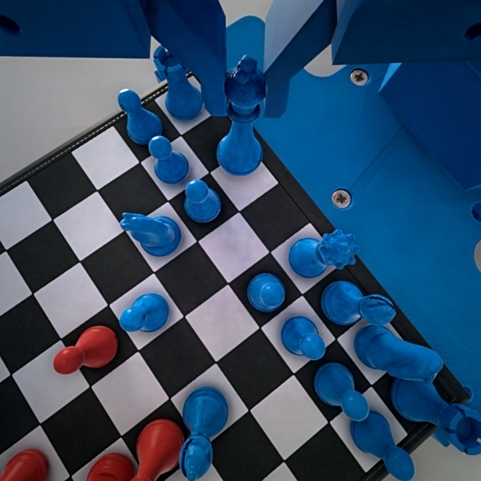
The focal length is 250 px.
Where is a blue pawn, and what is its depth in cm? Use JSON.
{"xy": [140, 313], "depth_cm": 8.2}
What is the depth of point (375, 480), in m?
0.094
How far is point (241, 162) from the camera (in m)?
0.089
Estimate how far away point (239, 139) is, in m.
0.080
